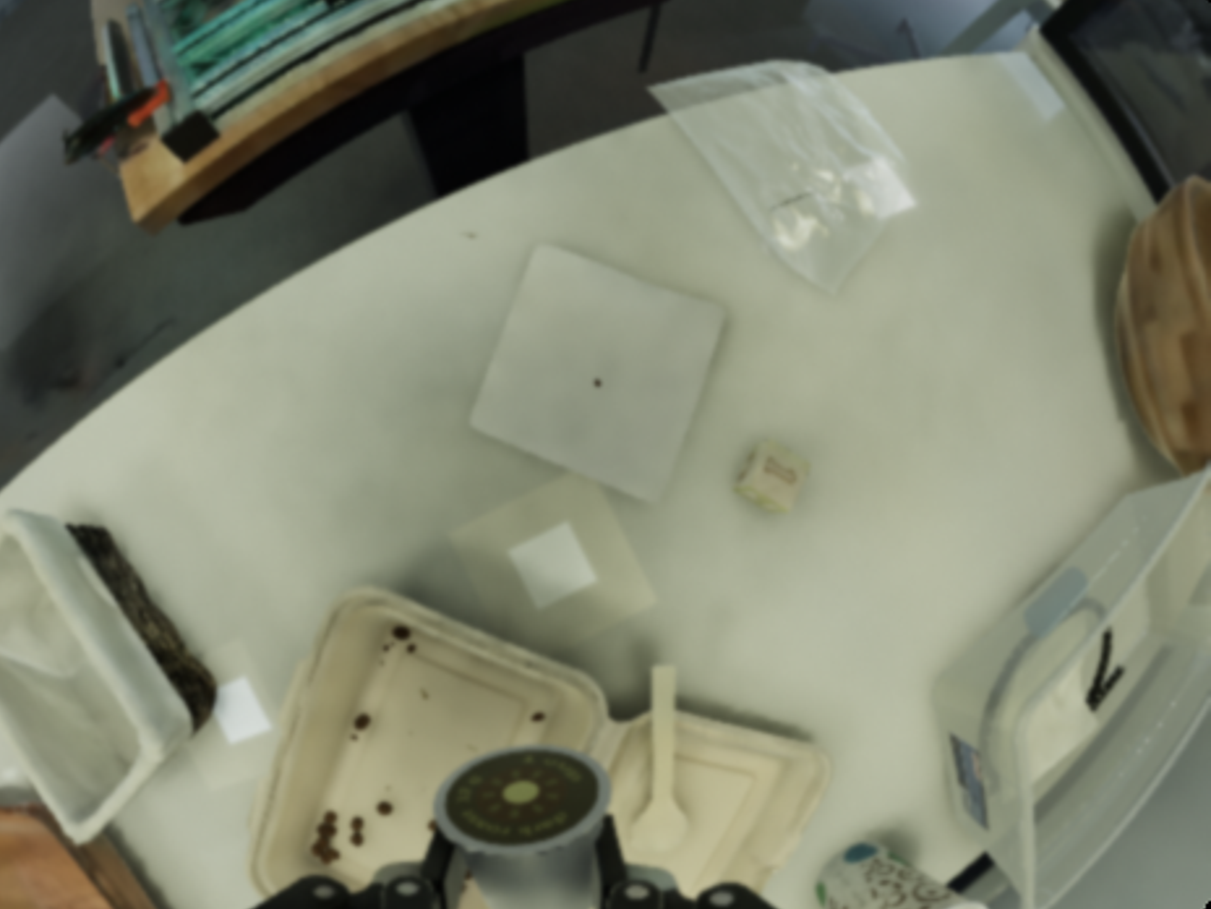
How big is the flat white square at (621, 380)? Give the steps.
True size ≈ 12.1 cm
Edges: (501, 335), (693, 407)
Size in the image = sqrt((693 - 501)^2 + (407 - 335)^2) = 205 px
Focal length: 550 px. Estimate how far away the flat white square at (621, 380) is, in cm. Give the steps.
Depth = focal length * true size / size in the image = 550 * 12.1 / 205 = 32.5 cm
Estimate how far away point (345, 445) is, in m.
0.315
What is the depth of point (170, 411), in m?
0.319
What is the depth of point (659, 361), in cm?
31.8
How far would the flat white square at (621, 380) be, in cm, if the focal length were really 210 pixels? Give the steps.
Depth = focal length * true size / size in the image = 210 * 12.1 / 205 = 12.4 cm
